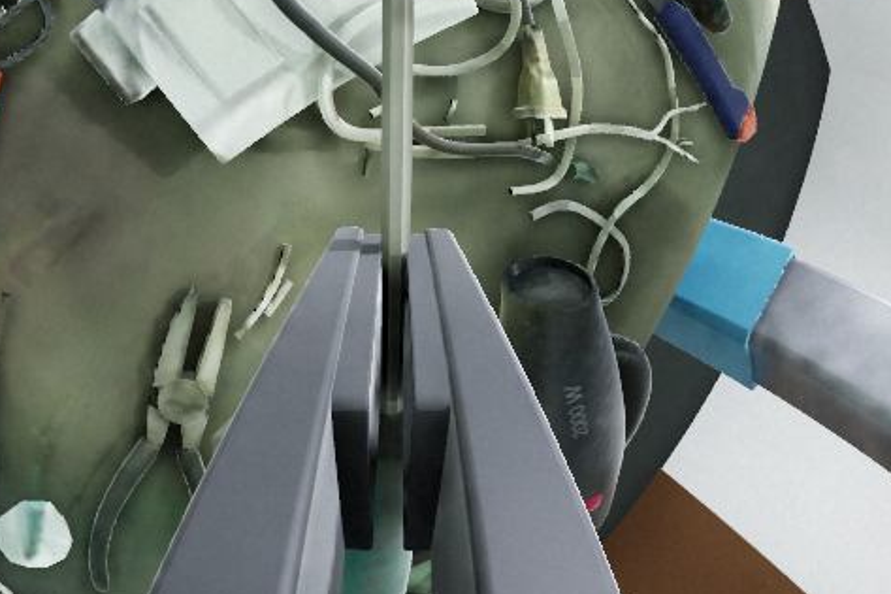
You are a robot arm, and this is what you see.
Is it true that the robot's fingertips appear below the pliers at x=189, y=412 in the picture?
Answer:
No.
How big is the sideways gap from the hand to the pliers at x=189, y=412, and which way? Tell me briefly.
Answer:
Estimate: 96 mm to the left.
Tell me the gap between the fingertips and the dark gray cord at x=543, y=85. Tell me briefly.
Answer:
185 mm, roughly.
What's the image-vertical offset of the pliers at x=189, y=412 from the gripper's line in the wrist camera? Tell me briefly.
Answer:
Estimate: 102 mm down.
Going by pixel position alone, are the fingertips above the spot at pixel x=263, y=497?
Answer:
Yes.
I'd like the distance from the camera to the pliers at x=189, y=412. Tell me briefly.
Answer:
Maybe 201 mm.
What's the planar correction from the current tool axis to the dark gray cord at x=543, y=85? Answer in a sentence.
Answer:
Move the gripper 74 mm to the right and 39 mm up.
